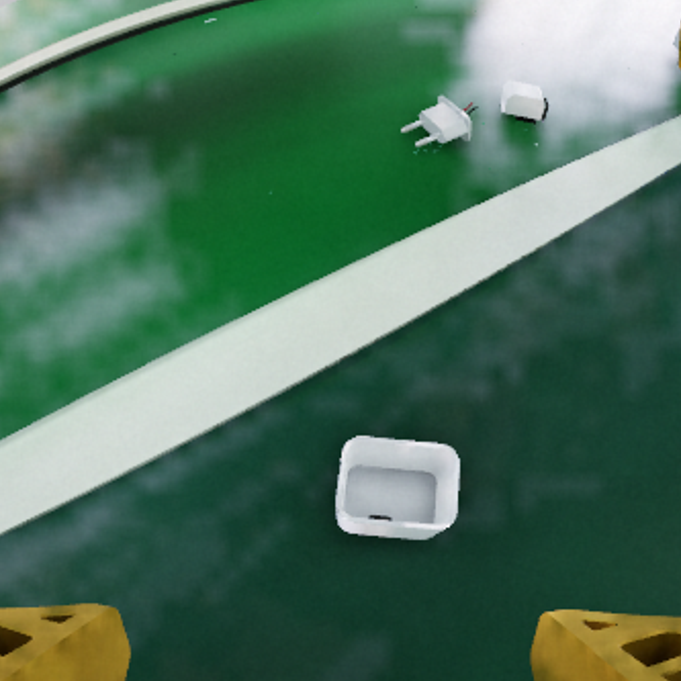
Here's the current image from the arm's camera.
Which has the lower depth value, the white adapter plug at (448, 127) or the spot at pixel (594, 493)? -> spot at pixel (594, 493)
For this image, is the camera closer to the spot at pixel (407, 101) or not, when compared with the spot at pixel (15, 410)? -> No
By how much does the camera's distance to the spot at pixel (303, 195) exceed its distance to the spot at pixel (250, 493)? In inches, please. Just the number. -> 4
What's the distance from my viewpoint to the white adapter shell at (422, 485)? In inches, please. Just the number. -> 7
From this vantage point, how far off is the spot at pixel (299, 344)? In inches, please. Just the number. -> 8
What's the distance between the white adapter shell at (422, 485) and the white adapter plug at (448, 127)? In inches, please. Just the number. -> 9
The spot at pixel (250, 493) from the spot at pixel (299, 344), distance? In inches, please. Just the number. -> 3
